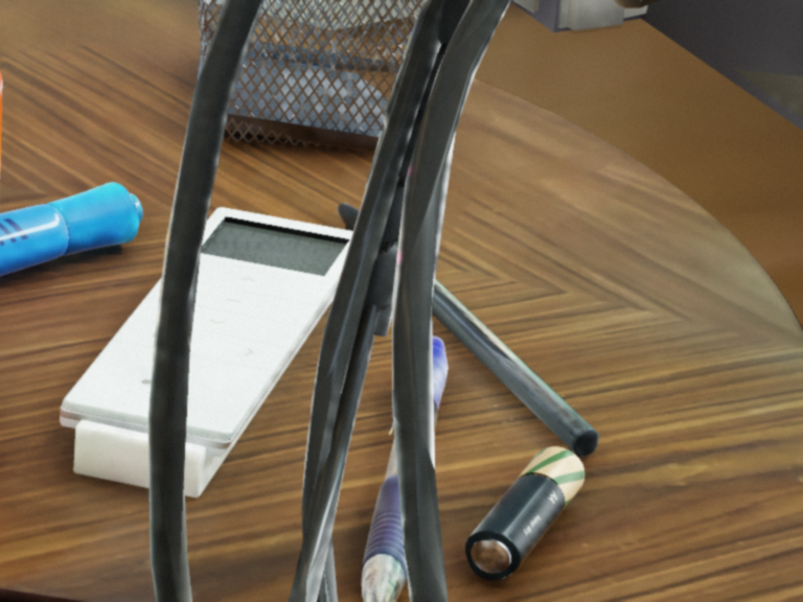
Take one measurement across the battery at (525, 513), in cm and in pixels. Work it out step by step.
True size: about 1.4 cm
Edges: (502, 495), (546, 531)
Apparent size = sqrt((546 - 502)^2 + (531 - 495)^2) = 57 px
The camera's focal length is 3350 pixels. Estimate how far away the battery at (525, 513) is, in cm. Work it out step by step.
Depth = focal length * true size / apparent size = 3350 * 1.4 / 57 = 82.3 cm
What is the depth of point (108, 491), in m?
0.817
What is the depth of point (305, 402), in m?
0.866
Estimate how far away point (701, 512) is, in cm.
82.6
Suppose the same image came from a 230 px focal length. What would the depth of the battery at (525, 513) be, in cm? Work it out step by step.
Depth = focal length * true size / apparent size = 230 * 1.4 / 57 = 5.6 cm
